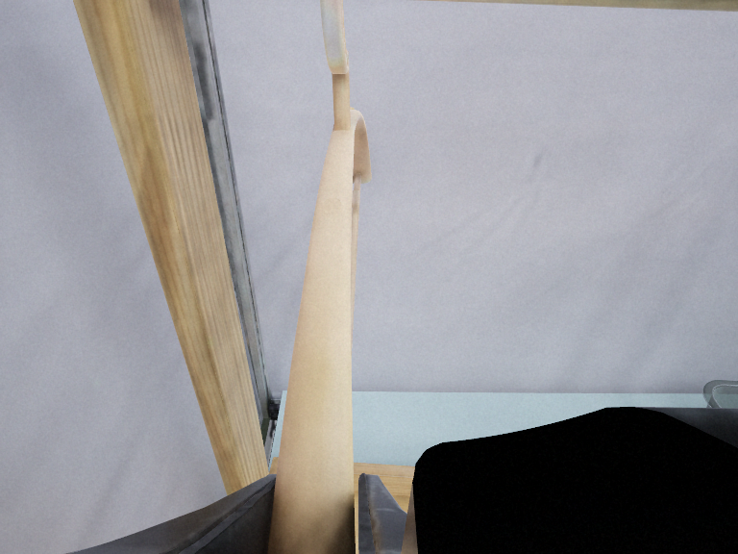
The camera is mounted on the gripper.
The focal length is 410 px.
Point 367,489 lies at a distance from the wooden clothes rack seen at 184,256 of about 14 centimetres.
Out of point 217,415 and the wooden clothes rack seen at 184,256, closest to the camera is the wooden clothes rack seen at 184,256.
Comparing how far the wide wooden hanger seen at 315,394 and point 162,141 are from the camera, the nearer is the wide wooden hanger seen at 315,394.
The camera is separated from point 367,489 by 10 centimetres.
